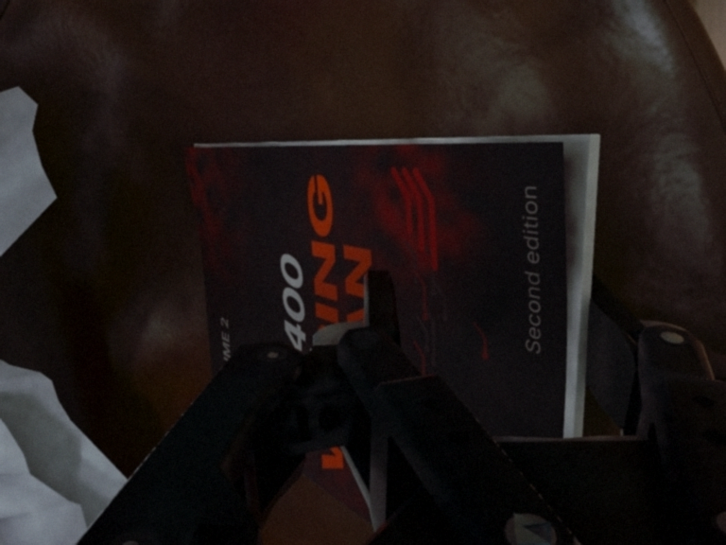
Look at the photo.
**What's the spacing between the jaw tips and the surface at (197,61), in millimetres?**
195 mm

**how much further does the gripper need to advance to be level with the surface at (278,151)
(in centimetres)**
7.8 cm

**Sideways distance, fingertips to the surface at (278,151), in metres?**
0.065 m to the left

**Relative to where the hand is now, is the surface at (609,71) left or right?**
Right

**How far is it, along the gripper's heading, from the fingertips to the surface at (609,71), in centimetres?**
5.4 cm

